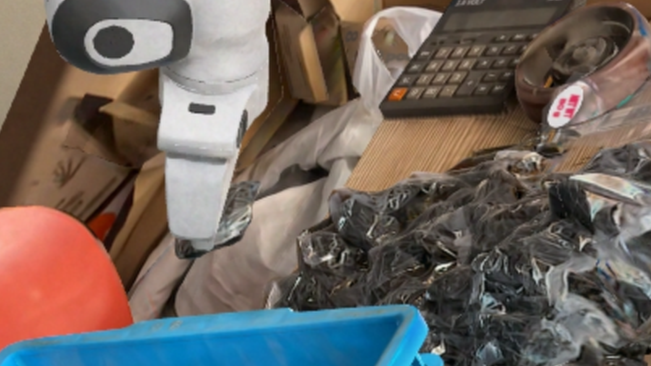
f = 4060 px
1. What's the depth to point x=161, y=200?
4.3 meters
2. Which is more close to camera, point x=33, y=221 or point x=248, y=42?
point x=248, y=42
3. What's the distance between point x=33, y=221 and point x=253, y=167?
0.3 meters
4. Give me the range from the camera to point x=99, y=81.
4.5 meters
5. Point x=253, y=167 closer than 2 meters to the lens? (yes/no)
no
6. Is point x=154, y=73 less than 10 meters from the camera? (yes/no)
yes
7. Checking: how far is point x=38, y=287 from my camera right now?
4.0 meters
